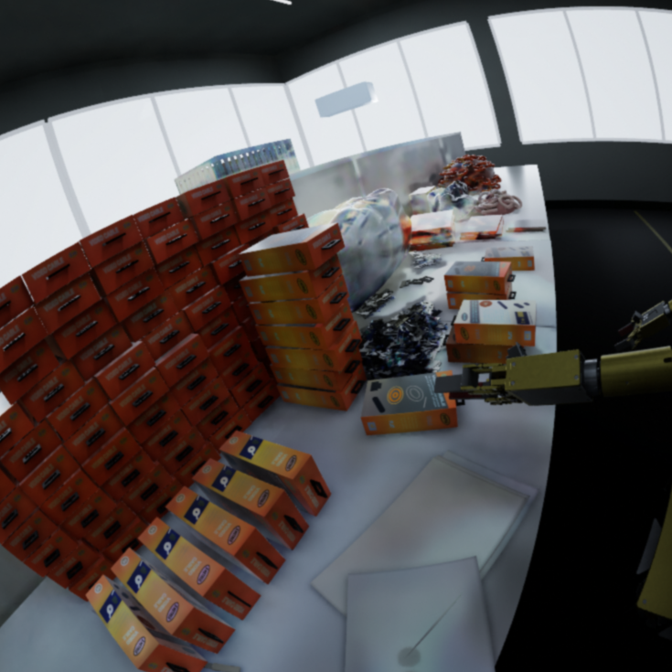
Query: distance from camera to point [474, 490]?
Result: ~16.8 in
Query: I'm trying to figure out if point [626, 411] or point [177, 293] is closer to the camera. Which?
Result: point [177, 293]
Query: Which is the more faraway one, the orange box seen at [402, 396] or the white rectangular panel seen at [410, 602]?
Result: the orange box
